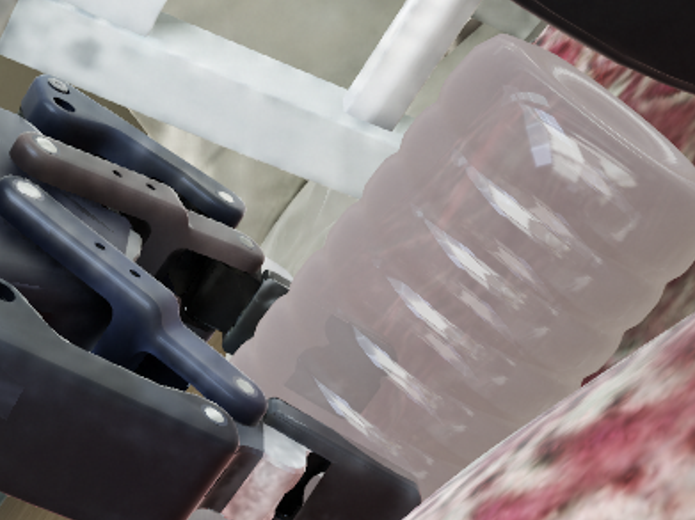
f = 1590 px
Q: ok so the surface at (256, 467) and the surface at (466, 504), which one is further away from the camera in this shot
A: The surface at (256, 467)
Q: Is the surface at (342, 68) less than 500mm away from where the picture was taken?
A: No
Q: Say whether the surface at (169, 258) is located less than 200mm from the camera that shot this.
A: No
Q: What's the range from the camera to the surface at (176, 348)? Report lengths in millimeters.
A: About 297mm
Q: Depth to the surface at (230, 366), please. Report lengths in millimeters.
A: About 304mm
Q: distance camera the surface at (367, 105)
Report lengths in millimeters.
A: About 622mm
